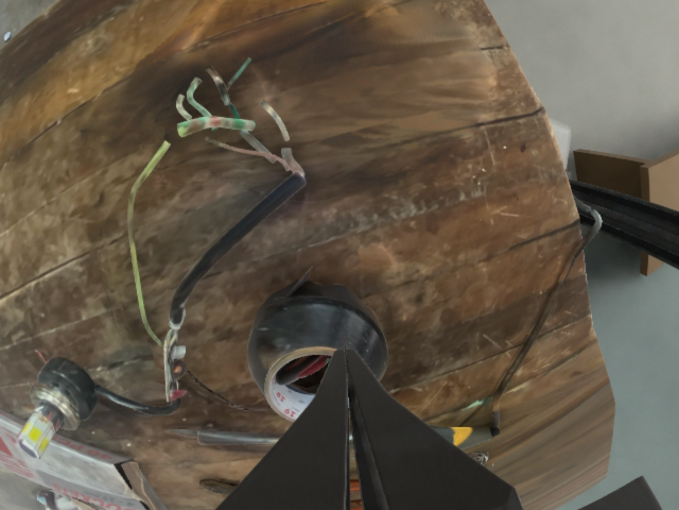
Let me know how far beyond the led headlight bulb at 73,394 the orange handled pliers at 216,487 sits along the viewing direction.
5.8 centimeters
Let me know how far beyond the point at 230,285 the point at 233,432 sits along the viewing direction.
3.5 centimeters
Compute the depth of the point at 593,120 in camera coordinates.
103.9 centimeters
Which is closer: the point at 90,184, the dark cable at 551,305?
the point at 90,184
Find the distance between the point at 258,244 and the camera.
18.2 centimeters
From the camera, how far is the point at 232,267?
18.5 centimeters
What's the depth of the point at 557,233 in this frame?
19.5 centimeters
What is the true 3D distance from the orange handled pliers at 216,487 to the led headlight bulb at 73,394?
15.3 centimeters
